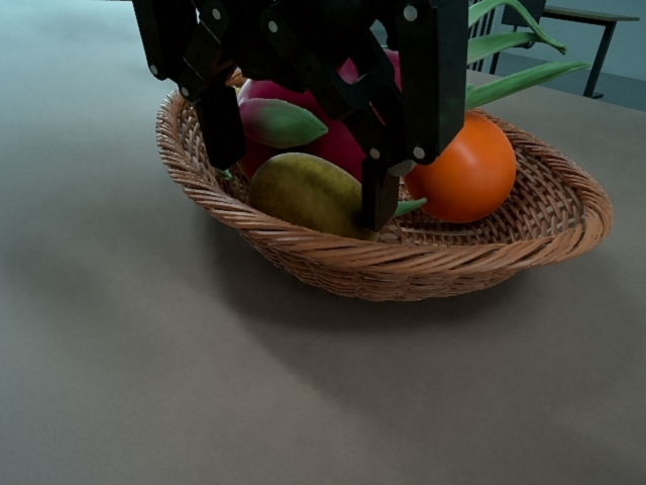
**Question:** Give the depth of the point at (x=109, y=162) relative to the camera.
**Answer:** 41 centimeters.

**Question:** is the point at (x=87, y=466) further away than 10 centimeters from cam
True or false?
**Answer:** True.

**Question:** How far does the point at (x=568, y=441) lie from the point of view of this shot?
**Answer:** 20 centimeters.

